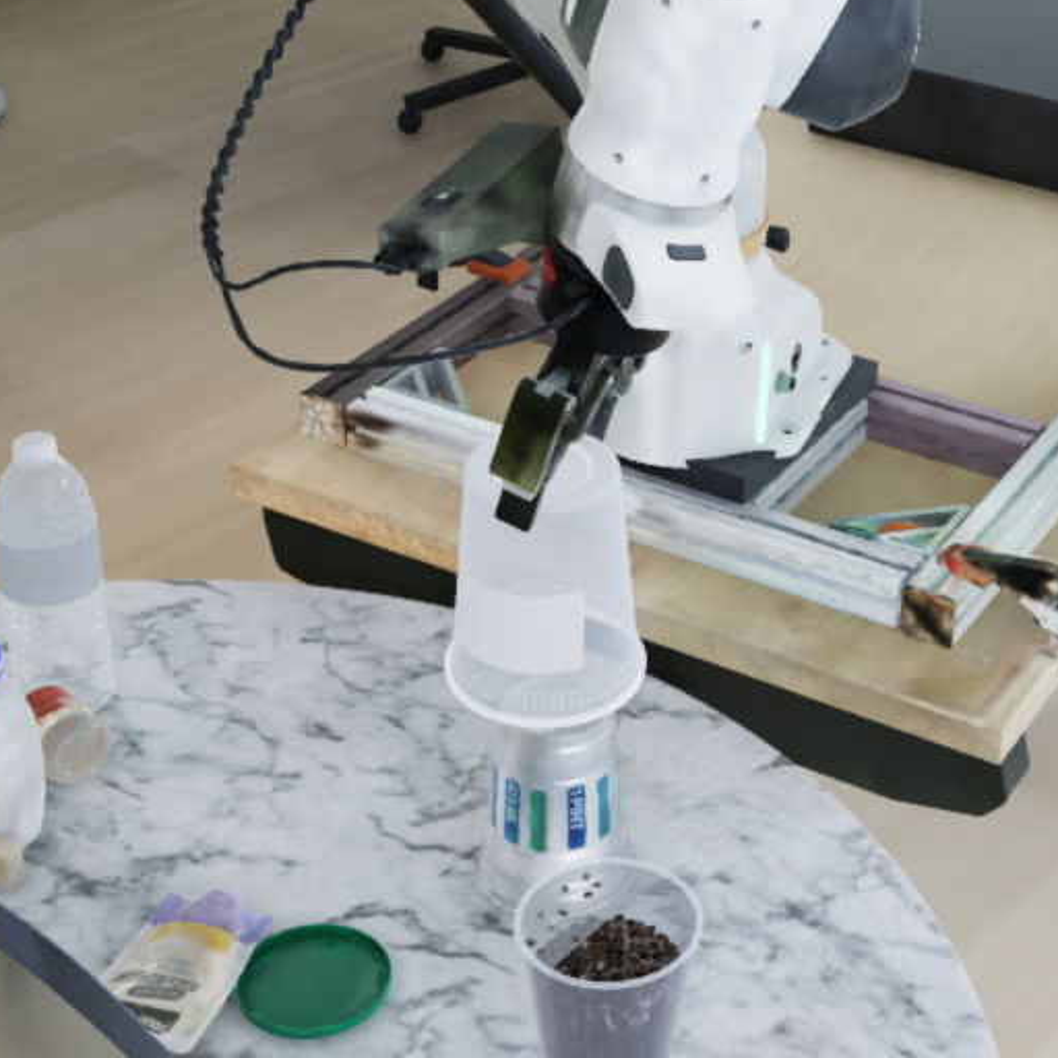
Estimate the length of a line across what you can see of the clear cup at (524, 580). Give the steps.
True size ≈ 9.6 cm
Opposite edges: (457, 580), (630, 580)
Apparent size = 630 - 457 = 173 px
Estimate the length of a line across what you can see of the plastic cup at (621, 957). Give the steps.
True size ≈ 8.6 cm
Opposite edges: (523, 957), (692, 957)
Apparent size = 692 - 523 = 169 px
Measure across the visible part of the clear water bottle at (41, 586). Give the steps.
True size ≈ 6.3 cm
Opposite edges: (0, 592), (103, 579)
Apparent size = √((103 - 0)² + (592 - 579)²) = 104 px
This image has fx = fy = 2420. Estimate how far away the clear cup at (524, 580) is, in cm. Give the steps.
Distance = focal length × true size / apparent size = 2420 × 9.6 / 173 = 134.3 cm
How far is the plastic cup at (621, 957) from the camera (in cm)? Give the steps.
Distance = focal length × true size / apparent size = 2420 × 8.6 / 169 = 123.1 cm
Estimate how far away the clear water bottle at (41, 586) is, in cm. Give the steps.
Distance = focal length × true size / apparent size = 2420 × 6.3 / 104 = 146.6 cm
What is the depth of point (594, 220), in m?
1.195
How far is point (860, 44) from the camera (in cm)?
123.8
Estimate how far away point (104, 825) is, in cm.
149.1
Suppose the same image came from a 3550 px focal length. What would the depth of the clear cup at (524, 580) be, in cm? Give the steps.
Distance = focal length × true size / apparent size = 3550 × 9.6 / 173 = 197.0 cm
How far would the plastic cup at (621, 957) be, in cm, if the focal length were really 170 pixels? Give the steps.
Distance = focal length × true size / apparent size = 170 × 8.6 / 169 = 8.7 cm
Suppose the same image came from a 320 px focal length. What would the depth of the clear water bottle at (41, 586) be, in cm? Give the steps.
Distance = focal length × true size / apparent size = 320 × 6.3 / 104 = 19.4 cm
